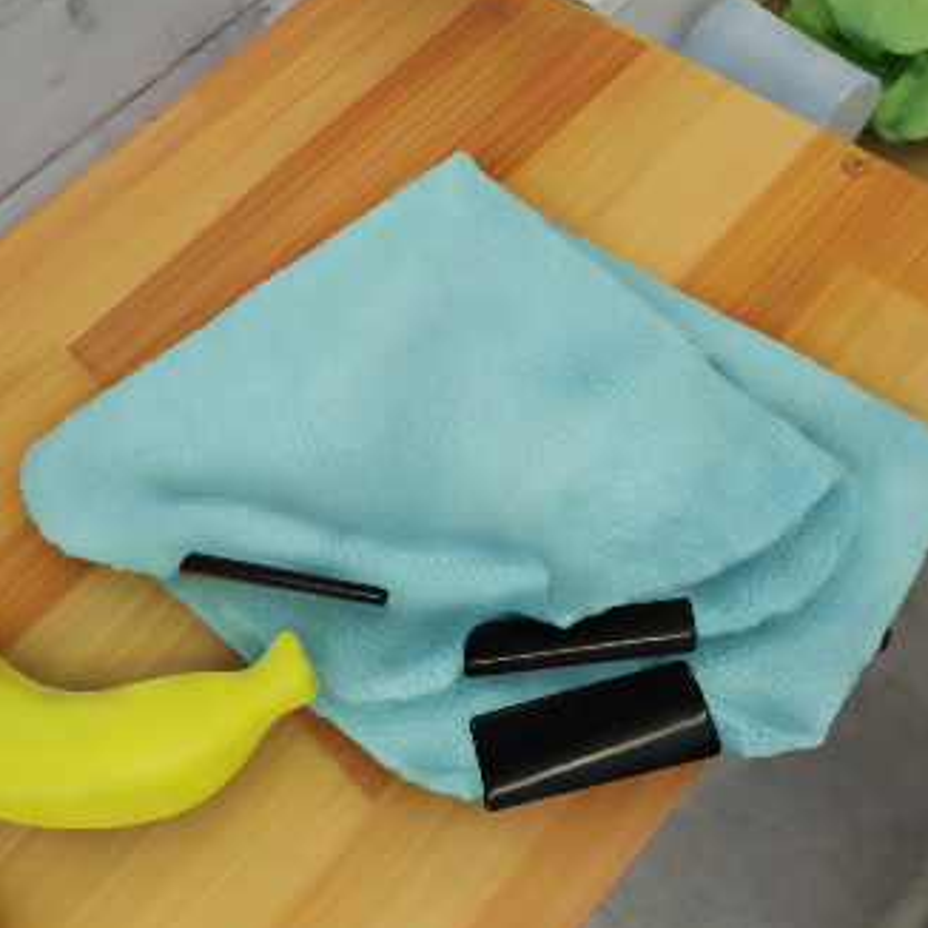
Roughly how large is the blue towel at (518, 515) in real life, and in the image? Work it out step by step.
Real span ≈ 17.2 cm
Edges: (201, 330), (842, 704)
Span in the image = √((842 - 201)² + (704 - 330)²) = 742 px
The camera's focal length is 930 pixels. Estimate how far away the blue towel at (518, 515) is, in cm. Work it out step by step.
Depth = focal length × real span / span in the image = 930 × 17.2 / 742 = 21.6 cm
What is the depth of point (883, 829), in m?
0.666
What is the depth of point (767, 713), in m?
0.190
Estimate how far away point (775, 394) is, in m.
0.235
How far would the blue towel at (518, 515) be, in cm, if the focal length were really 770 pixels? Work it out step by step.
Depth = focal length × real span / span in the image = 770 × 17.2 / 742 = 17.8 cm
